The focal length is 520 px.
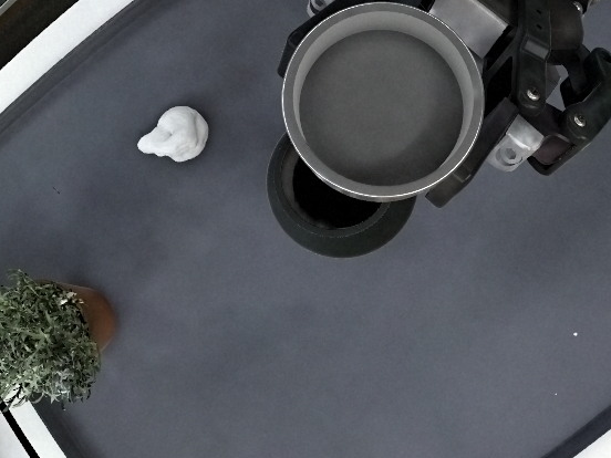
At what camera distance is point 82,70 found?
490mm

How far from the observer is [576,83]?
0.595 ft

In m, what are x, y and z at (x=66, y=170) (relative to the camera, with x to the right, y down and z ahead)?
(-0.247, -0.054, 0.494)

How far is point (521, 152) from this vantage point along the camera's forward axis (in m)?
0.15

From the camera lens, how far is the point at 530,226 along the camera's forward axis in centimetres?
43.6

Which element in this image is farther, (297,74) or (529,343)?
(529,343)

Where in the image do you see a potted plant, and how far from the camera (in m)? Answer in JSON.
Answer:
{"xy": [45, 343], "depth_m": 0.385}

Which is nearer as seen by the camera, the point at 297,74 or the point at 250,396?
the point at 297,74

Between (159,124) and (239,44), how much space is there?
107 millimetres

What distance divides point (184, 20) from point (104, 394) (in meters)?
0.39

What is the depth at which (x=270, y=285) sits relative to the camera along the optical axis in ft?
1.53

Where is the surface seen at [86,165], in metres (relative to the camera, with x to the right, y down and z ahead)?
(-0.222, -0.060, 0.491)

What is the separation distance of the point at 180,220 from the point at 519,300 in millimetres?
320

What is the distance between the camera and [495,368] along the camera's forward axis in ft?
1.46

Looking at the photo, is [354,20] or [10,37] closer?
[354,20]

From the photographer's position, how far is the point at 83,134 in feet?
1.61

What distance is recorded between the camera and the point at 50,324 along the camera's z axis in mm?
361

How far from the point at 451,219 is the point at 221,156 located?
0.708 ft
